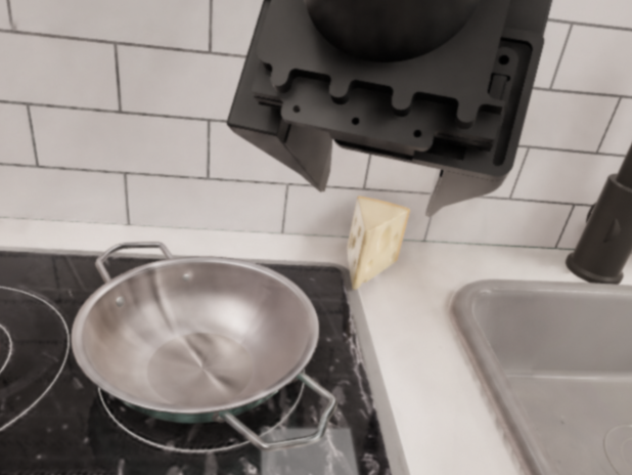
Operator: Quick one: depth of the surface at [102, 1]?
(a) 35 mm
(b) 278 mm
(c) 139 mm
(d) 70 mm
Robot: b
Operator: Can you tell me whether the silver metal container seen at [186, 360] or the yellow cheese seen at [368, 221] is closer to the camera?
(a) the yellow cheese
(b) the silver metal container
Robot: b
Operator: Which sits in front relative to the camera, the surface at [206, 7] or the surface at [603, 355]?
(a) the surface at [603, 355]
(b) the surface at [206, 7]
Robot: b
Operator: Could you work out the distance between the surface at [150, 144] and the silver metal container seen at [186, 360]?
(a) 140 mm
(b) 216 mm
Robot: a
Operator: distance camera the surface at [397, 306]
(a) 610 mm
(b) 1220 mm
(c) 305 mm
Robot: c
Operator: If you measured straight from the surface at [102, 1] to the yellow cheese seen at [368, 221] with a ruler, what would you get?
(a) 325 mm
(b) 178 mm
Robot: b
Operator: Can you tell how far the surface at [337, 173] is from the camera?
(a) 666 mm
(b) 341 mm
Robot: b
